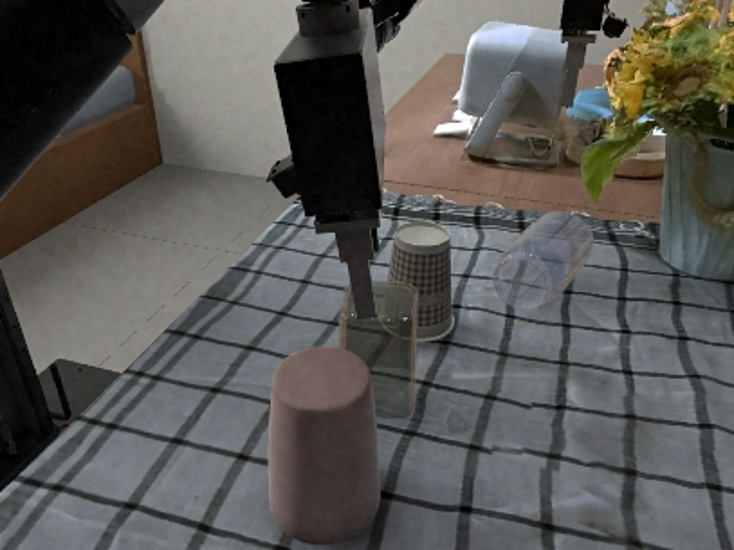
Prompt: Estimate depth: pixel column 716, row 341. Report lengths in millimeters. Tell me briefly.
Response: 576 millimetres.

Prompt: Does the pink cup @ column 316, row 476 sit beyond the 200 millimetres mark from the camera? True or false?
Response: True

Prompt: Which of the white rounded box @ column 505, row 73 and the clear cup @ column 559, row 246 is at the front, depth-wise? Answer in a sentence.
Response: I'd say the clear cup.

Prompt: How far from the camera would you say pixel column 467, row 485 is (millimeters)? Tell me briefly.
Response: Approximately 425 millimetres.

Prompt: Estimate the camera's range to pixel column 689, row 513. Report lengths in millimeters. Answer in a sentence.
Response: I'd say 409 millimetres.

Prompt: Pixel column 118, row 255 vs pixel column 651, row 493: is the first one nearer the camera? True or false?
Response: False

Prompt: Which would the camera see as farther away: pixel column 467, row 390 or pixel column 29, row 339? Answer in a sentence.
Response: The farther one is pixel column 29, row 339.

